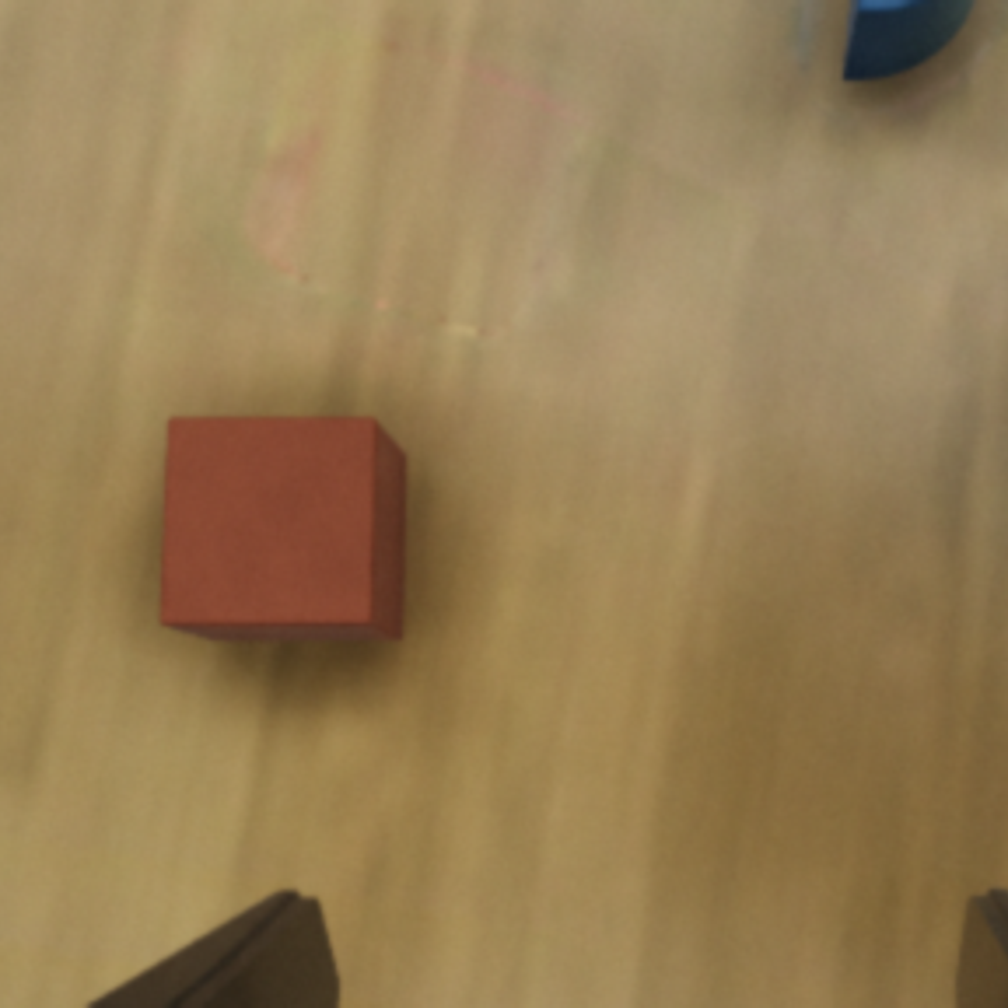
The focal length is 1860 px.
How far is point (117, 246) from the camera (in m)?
0.26
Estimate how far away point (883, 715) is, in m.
0.25
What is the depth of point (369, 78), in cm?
26.2
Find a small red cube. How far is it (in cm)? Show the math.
Pixel: (253, 533)
Endpoints: (164, 528), (405, 528)
Span in pixels = 405 − 164 = 241 px
Actual span ≈ 3.2 cm
Depth = focal length × actual span / span in pixels = 1860 × 3.2 / 241 = 24.7 cm
